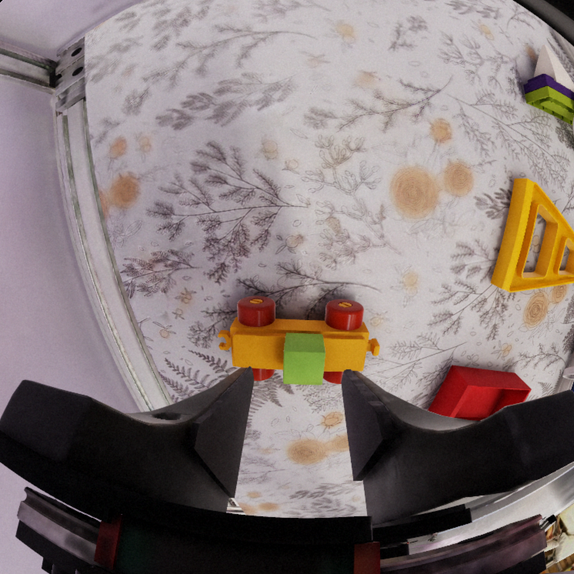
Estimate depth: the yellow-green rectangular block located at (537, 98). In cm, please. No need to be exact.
13 cm.
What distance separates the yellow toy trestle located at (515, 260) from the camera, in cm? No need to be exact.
17 cm.
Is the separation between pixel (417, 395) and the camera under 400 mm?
Yes.
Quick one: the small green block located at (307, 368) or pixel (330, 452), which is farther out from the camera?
Pixel (330, 452).
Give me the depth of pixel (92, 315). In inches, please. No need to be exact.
11 in.
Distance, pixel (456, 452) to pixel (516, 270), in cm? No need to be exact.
22 cm.
